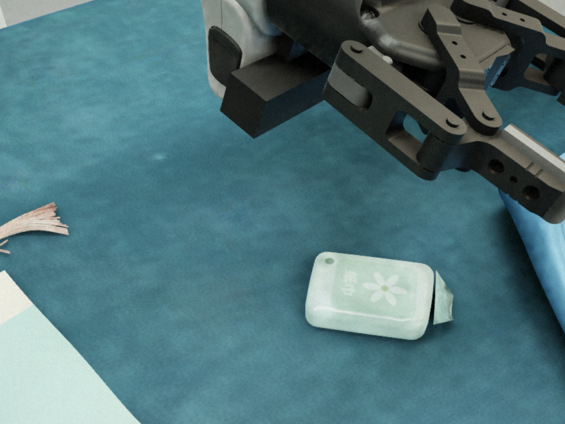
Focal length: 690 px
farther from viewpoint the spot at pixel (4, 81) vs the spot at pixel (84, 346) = The spot at pixel (4, 81)
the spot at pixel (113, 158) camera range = 55.4 centimetres
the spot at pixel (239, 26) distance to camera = 33.5 centimetres
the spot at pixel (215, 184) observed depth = 53.1 centimetres
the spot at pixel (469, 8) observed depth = 30.4 centimetres
